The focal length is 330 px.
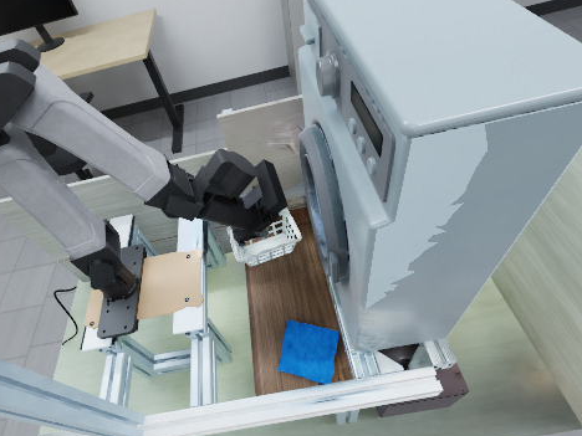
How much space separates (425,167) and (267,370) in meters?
0.48

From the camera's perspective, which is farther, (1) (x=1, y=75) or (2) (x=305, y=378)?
(2) (x=305, y=378)

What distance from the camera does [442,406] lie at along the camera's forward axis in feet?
2.03

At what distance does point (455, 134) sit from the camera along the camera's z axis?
0.796 feet

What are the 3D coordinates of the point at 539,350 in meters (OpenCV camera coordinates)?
(0.491, 0.274, 0.684)

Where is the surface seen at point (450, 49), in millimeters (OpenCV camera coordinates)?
(121, -128, 288)

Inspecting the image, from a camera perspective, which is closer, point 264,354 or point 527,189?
point 527,189

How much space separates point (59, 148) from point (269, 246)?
1.83 m

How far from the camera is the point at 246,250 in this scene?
0.78 meters

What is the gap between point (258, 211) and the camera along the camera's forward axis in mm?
605

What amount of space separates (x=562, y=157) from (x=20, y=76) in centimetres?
47.2

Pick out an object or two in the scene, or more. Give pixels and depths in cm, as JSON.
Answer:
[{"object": "washing machine soap drawer", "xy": [315, 35], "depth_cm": 44.9}, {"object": "white basket", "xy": [281, 239], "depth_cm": 78.8}, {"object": "washing machine dial", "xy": [325, 67], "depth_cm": 37.7}, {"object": "washing machine door", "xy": [325, 213], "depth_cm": 43.6}, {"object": "blue cloth", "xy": [316, 360], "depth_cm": 58.6}]

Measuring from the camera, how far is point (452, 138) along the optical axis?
0.24m

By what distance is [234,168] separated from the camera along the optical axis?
50.7cm

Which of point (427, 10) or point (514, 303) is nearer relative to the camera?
point (427, 10)

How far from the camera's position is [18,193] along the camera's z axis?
1.293 feet

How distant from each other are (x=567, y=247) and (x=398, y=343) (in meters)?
0.32

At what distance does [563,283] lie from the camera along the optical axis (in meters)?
0.60
